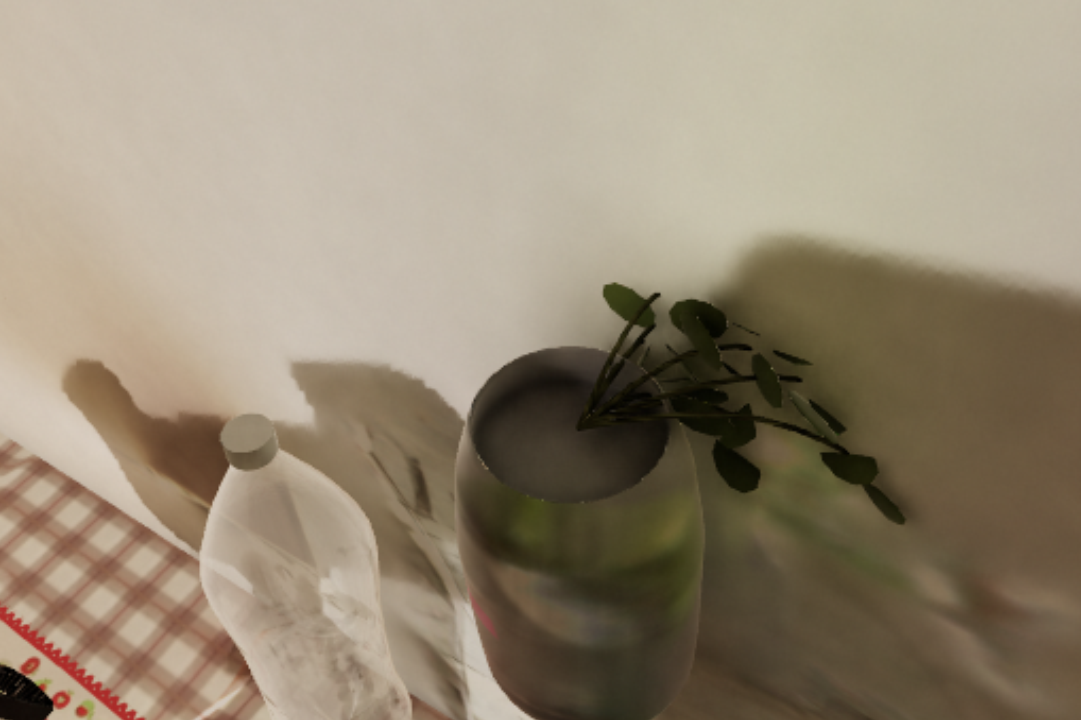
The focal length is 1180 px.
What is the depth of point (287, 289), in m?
0.647
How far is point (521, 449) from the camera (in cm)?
47.6
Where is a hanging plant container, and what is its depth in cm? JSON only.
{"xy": [548, 438], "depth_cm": 47.7}
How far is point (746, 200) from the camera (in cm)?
40.6
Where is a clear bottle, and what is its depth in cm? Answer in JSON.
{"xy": [287, 563], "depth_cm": 69.3}
